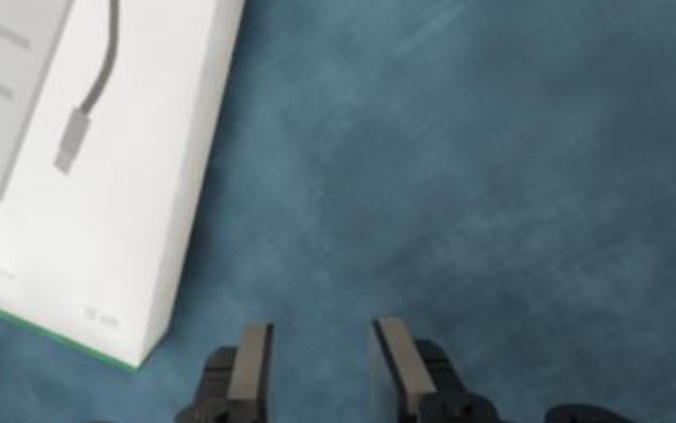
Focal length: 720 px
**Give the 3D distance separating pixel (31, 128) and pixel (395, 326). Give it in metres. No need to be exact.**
0.13 meters.

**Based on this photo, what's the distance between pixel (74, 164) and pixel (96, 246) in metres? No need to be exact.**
0.03 meters.

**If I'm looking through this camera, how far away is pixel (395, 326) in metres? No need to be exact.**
0.15 meters.

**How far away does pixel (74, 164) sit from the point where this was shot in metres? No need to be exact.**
0.21 meters.

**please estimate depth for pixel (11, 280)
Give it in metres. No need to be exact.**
0.23 meters.

